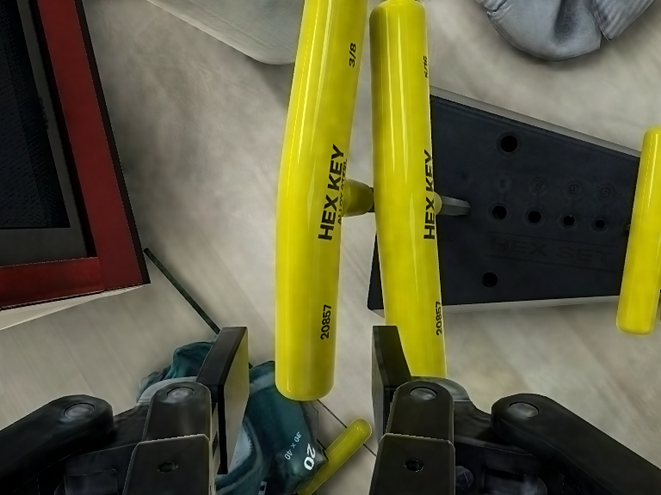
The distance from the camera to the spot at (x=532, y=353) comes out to 14 inches.
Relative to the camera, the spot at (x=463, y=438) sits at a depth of 4 inches.
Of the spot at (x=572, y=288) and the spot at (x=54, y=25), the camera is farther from the spot at (x=54, y=25).
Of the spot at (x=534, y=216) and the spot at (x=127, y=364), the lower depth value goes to the spot at (x=534, y=216).
